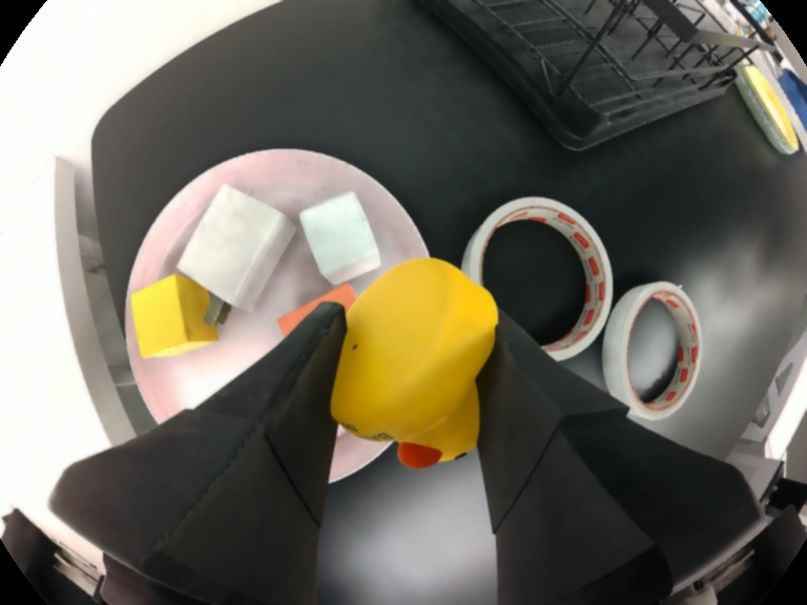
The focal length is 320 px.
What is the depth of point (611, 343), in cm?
16.8
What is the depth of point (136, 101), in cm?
17.7
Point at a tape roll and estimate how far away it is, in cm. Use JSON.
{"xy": [603, 283], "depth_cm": 16.1}
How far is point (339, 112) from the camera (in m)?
0.182
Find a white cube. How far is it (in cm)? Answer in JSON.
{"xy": [335, 244], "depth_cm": 13.6}
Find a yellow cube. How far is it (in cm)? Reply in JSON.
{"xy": [181, 317], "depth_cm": 12.9}
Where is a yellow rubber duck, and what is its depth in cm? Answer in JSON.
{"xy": [409, 368], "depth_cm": 5.7}
